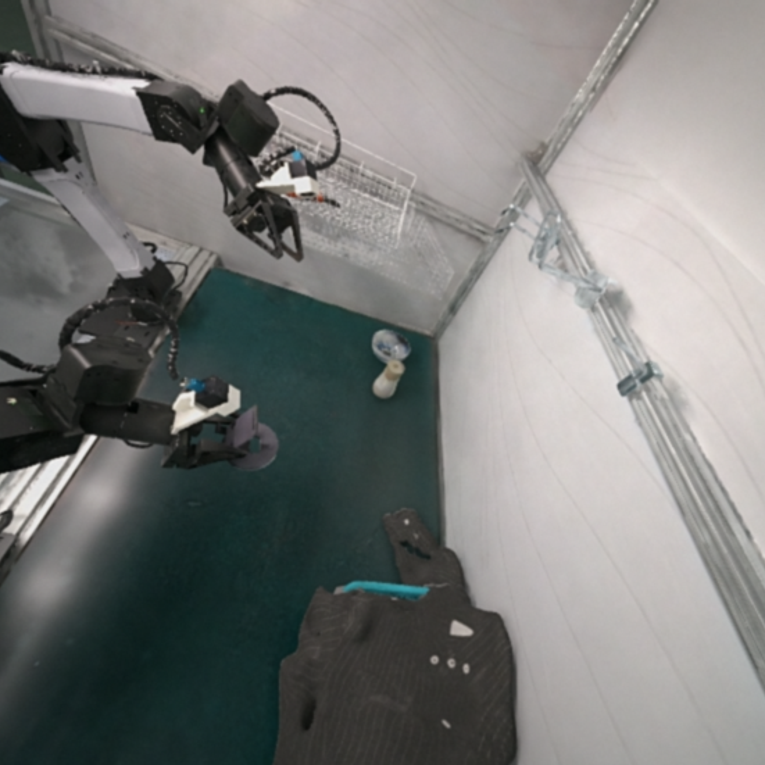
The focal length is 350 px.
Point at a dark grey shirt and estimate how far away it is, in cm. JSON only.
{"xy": [375, 704], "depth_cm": 48.6}
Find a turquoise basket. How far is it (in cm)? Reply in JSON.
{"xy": [381, 589], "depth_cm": 60.3}
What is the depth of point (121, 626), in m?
0.526
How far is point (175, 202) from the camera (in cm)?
93.2
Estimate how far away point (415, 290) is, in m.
1.137
